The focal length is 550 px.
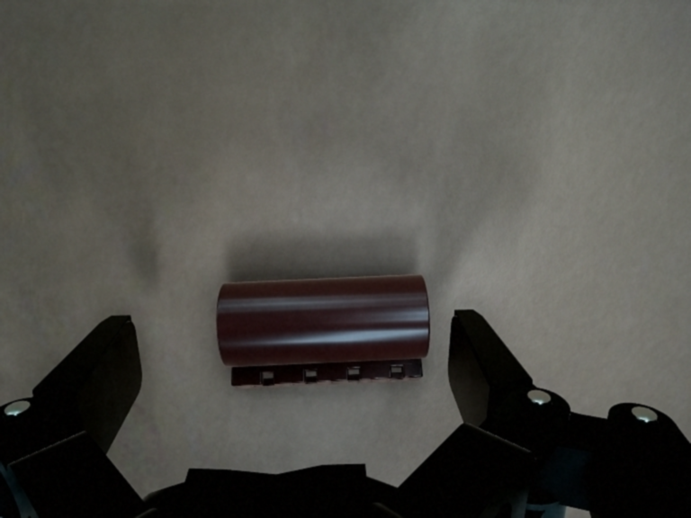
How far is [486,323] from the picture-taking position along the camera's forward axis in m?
0.146

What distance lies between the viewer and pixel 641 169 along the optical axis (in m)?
0.173

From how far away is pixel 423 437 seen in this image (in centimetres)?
20.5

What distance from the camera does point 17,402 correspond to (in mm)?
108

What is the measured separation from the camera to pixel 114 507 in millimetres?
80

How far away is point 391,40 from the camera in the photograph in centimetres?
15.8

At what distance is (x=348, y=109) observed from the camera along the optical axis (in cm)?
16.4

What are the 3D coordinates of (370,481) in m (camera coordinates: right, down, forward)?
(0.004, 0.037, 0.093)

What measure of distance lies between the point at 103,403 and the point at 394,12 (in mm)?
128

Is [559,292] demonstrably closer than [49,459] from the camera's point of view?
No

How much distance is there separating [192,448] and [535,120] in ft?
0.536

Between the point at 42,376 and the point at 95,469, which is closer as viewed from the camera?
the point at 95,469

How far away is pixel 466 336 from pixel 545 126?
7.3cm

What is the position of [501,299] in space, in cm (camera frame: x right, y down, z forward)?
(5.3, 1.3, 18.7)

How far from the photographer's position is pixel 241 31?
156 millimetres

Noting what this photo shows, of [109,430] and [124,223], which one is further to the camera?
[124,223]

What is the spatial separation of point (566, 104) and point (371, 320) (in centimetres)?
8.7
